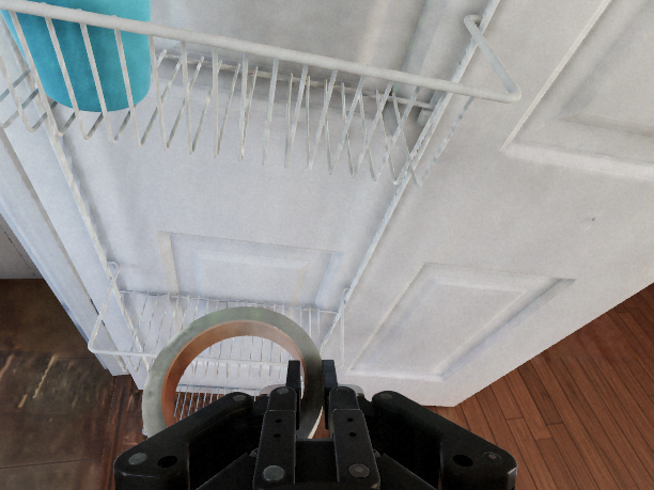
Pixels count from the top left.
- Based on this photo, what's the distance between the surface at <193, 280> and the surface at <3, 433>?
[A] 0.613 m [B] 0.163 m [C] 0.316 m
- A
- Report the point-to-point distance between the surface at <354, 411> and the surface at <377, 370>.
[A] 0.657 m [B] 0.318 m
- A
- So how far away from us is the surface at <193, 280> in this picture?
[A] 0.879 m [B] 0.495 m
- B
